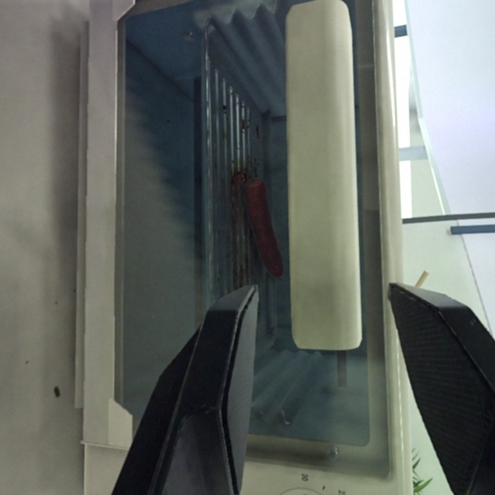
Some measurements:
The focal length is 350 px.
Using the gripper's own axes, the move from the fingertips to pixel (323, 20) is 1mm right, 75mm up and 55mm forward.
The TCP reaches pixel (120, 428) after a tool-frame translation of 89mm left, 94mm down and 17mm forward.
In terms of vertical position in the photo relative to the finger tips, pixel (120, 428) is further down.
